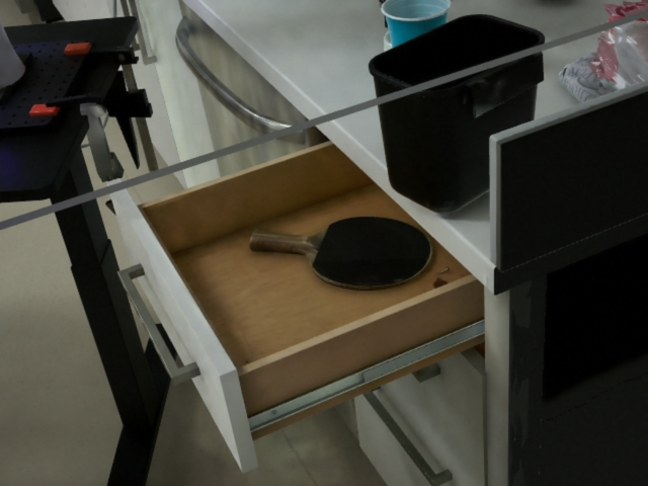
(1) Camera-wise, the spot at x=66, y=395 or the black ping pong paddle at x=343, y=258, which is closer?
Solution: black ping pong paddle at x=343, y=258
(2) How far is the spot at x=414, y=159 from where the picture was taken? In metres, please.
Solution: 1.05
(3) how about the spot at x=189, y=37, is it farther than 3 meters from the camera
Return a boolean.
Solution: false
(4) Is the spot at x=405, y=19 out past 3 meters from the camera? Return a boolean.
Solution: false
